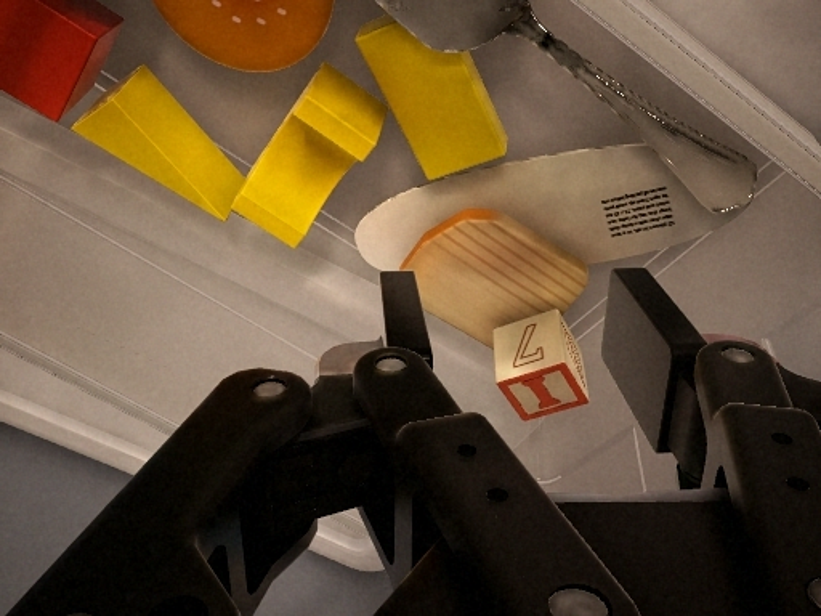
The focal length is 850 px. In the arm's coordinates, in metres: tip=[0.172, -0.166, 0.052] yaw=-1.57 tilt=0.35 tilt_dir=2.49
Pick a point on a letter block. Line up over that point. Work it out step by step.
Letter block: at (523, 368)
Spot straight below the gripper: (538, 29)
Offset right in the image ≈ 0.012 m
Offset up in the image ≈ -0.125 m
Image right, in the arm's axes = (cos(yaw), sin(yaw)) = (cos(-1.57), sin(-1.57)) = (0.001, -1.000)
Image up, in the arm's axes = (-sin(yaw), cos(yaw)) = (1.000, 0.001)
Move = offset right * image right + offset up * image up = 0.012 * (0.001, -1.000) + (-0.125) * (1.000, 0.001) = (-0.125, -0.012) m
New position = tip + move = (0.172, -0.166) + (-0.125, -0.012) = (0.047, -0.178) m
Distance to move = sqrt((-0.125)^2 + (-0.012)^2) = 0.126 m
Lined up already (within 0.02 m)? 0.126 >= 0.02, so no
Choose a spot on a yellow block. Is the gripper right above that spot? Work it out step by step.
Yellow block: at (300, 143)
Spot straight below the gripper: (538, 29)
Offset right in the image ≈ -0.082 m
Offset up in the image ≈ -0.047 m
Image right, in the arm's axes = (cos(yaw), sin(yaw)) = (cos(-1.57), sin(-1.57)) = (0.001, -1.000)
Image up, in the arm's axes = (-sin(yaw), cos(yaw)) = (1.000, 0.001)
Move = offset right * image right + offset up * image up = -0.082 * (0.001, -1.000) + (-0.047) * (1.000, 0.001) = (-0.047, 0.082) m
New position = tip + move = (0.172, -0.166) + (-0.047, 0.082) = (0.125, -0.084) m
Distance to move = sqrt((-0.047)^2 + 0.082^2) = 0.095 m
Lined up (within 0.02 m)? 0.095 >= 0.02, so no
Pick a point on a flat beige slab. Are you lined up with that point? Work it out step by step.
Flat beige slab: at (619, 215)
Spot straight below the gripper: (538, 29)
Offset right in the image ≈ 0.041 m
Offset up in the image ≈ -0.070 m
Image right, in the arm's axes = (cos(yaw), sin(yaw)) = (cos(-1.57), sin(-1.57)) = (0.001, -1.000)
Image up, in the arm's axes = (-sin(yaw), cos(yaw)) = (1.000, 0.001)
Move = offset right * image right + offset up * image up = 0.041 * (0.001, -1.000) + (-0.070) * (1.000, 0.001) = (-0.070, -0.041) m
New position = tip + move = (0.172, -0.166) + (-0.070, -0.041) = (0.102, -0.207) m
Distance to move = sqrt((-0.070)^2 + (-0.041)^2) = 0.081 m
Lined up (within 0.02 m)? 0.081 >= 0.02, so no
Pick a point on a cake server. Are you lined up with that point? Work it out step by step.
Cake server: at (720, 185)
Spot straight below the gripper: (538, 29)
Offset right in the image ≈ 0.072 m
Offset up in the image ≈ -0.047 m
Image right, in the arm's axes = (cos(yaw), sin(yaw)) = (cos(-1.57), sin(-1.57)) = (0.001, -1.000)
Image up, in the arm's axes = (-sin(yaw), cos(yaw)) = (1.000, 0.001)
Move = offset right * image right + offset up * image up = 0.072 * (0.001, -1.000) + (-0.047) * (1.000, 0.001) = (-0.047, -0.072) m
New position = tip + move = (0.172, -0.166) + (-0.047, -0.072) = (0.125, -0.238) m
Distance to move = sqrt((-0.047)^2 + (-0.072)^2) = 0.086 m
Lined up (within 0.02 m)? 0.086 >= 0.02, so no
